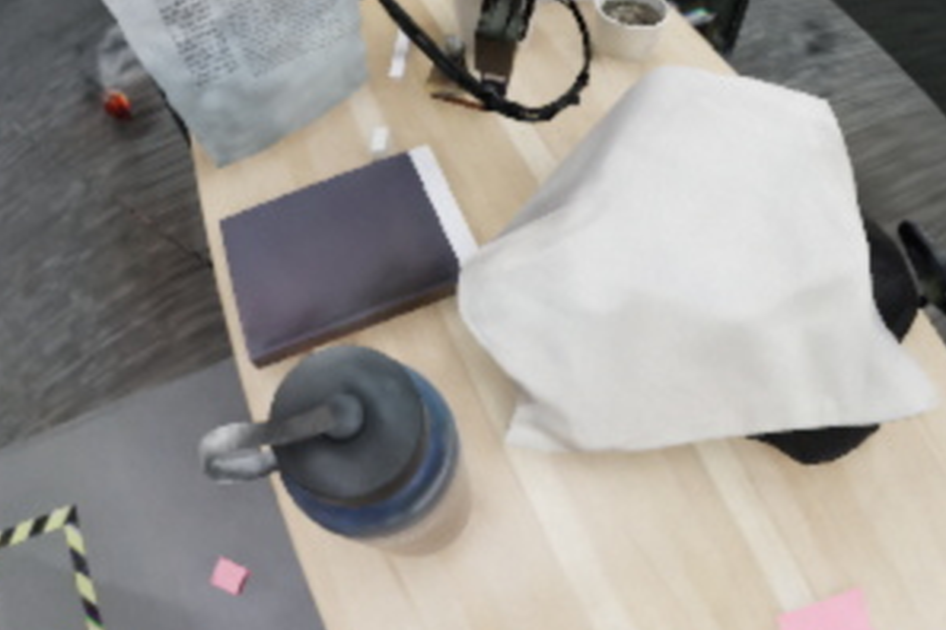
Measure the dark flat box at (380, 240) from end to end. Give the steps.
True span ~ 20.7 cm
Edges: (236, 295), (460, 210)
Apparent span = sqrt((460 - 236)**2 + (295 - 210)**2) = 240 px
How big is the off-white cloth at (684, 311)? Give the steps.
True span ~ 25.4 cm
Edges: (614, 101), (726, 435)
Apparent span = sqrt((726 - 614)**2 + (435 - 101)**2) = 352 px
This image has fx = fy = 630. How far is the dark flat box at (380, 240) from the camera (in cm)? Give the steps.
Depth = focal length * true span / apparent span = 630 * 20.7 / 240 = 54.3 cm
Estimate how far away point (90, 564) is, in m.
1.280
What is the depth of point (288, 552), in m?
1.337
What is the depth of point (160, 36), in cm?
42.6
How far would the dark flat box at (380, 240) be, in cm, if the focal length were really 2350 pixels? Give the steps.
Depth = focal length * true span / apparent span = 2350 * 20.7 / 240 = 202.7 cm
